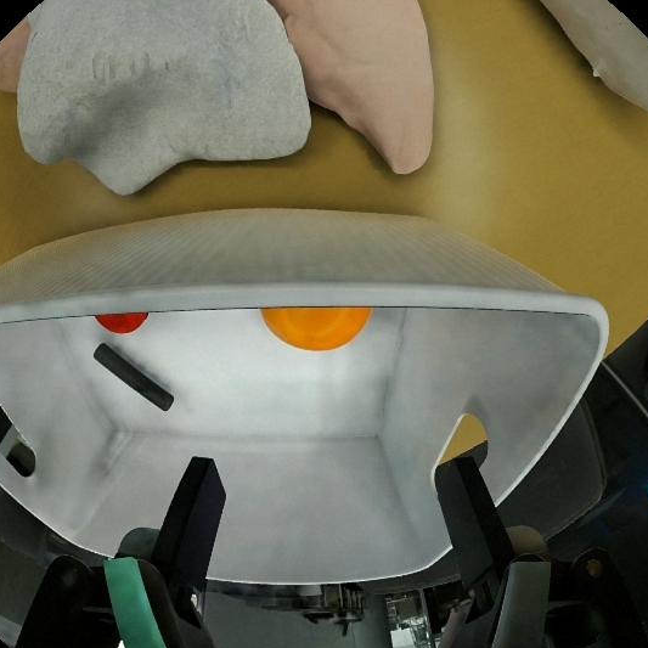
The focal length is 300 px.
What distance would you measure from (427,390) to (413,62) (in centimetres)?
22.7

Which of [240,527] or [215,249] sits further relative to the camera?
[240,527]

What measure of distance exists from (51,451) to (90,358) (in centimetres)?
11.1

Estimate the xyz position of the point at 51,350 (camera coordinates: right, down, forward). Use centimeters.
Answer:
(-27.6, 2.2, 22.1)

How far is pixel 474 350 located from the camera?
0.520 ft

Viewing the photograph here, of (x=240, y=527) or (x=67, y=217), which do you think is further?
(x=240, y=527)

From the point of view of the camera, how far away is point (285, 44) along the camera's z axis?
0.377ft

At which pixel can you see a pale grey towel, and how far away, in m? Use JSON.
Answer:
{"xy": [227, 78], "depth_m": 0.123}

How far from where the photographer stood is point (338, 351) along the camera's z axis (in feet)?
0.888

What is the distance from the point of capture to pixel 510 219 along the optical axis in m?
0.212

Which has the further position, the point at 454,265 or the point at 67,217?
the point at 67,217

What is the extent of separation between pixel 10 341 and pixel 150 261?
0.229 m

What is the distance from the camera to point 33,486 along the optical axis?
162 millimetres

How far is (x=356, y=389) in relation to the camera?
296mm

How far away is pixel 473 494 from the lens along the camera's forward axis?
67 millimetres

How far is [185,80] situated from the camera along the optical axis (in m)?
0.112

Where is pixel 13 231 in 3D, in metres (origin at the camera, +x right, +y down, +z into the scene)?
(-0.303, -0.097, 0.178)

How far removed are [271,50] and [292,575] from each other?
389 mm
